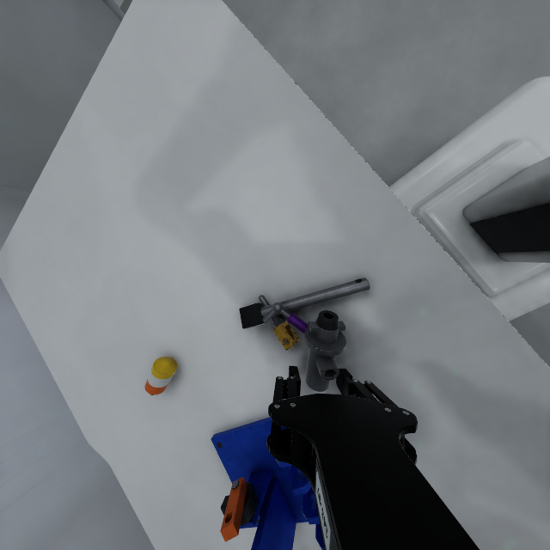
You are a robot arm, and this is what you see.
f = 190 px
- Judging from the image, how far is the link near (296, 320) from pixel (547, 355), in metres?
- 1.139 m
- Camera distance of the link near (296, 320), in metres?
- 0.181 m
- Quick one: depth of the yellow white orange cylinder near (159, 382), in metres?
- 0.237 m
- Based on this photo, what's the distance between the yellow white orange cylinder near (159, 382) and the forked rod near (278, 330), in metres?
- 0.175 m
